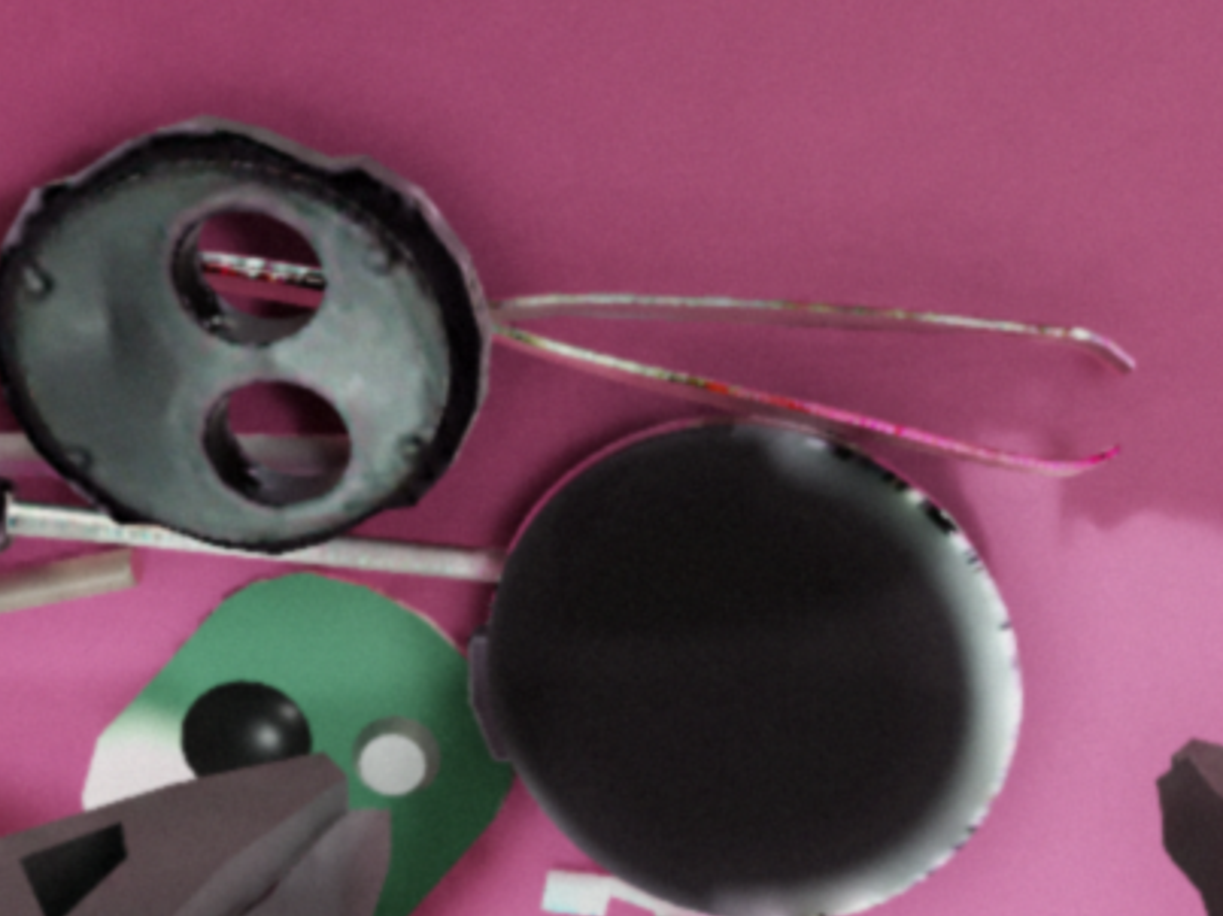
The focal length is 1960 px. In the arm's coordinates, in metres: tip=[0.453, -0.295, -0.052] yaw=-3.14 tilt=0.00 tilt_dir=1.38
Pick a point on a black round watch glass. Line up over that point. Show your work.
Black round watch glass: pixel (826, 653)
Spot straight below the gripper: (776, 680)
Gap right in the picture ≈ 0.004 m
Gap up in the picture ≈ 0.002 m
Picture right, in the arm's axes = (cos(yaw), sin(yaw)) = (cos(-3.14), sin(-3.14)) = (-1.000, -0.002)
Picture up, in the arm's axes = (-sin(yaw), cos(yaw)) = (0.002, -1.000)
Move = gap right × picture right + gap up × picture up = 0.004 × (-1.000, -0.002) + 0.002 × (0.002, -1.000) = (-0.004, -0.002) m
Goal = tip + move = (0.453, -0.295) + (-0.004, -0.002) = (0.449, -0.297) m
Length of the move = √((-0.004)² + (-0.002)²) = 0.004 m
Lined up to begin with (within 0.02 m)? 0.004 < 0.02, so yes
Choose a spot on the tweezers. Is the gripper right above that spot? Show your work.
Tweezers: pixel (748, 313)
Spot straight below the gripper: (776, 680)
Gap right in the picture ≈ -0.002 m
Gap up in the picture ≈ 0.026 m
Picture right, in the arm's axes = (cos(yaw), sin(yaw)) = (cos(-3.14), sin(-3.14)) = (-1.000, -0.002)
Picture up, in the arm's axes = (-sin(yaw), cos(yaw)) = (0.002, -1.000)
Move = gap right × picture right + gap up × picture up = -0.002 × (-1.000, -0.002) + 0.026 × (0.002, -1.000) = (0.002, -0.026) m
Goal = tip + move = (0.453, -0.295) + (0.002, -0.026) = (0.455, -0.321) m
Length of the move = √(0.002² + (-0.026)²) = 0.026 m
Lined up (within 0.02 m)? 0.026 ≥ 0.02, so no
